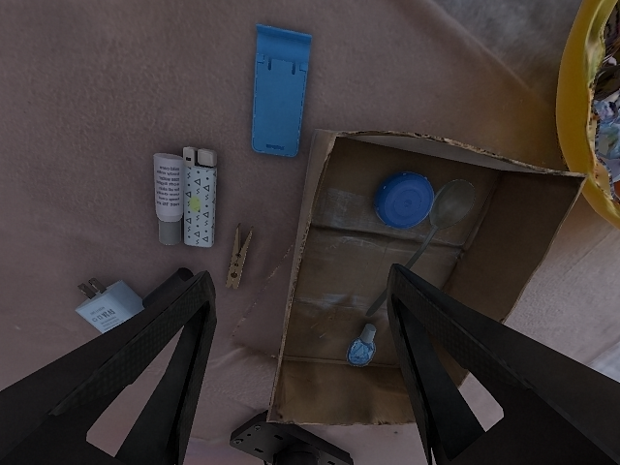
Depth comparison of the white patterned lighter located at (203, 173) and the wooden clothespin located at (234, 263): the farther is the wooden clothespin.
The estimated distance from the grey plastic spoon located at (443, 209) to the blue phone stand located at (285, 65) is 0.179m.
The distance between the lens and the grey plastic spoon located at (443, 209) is 0.219m.
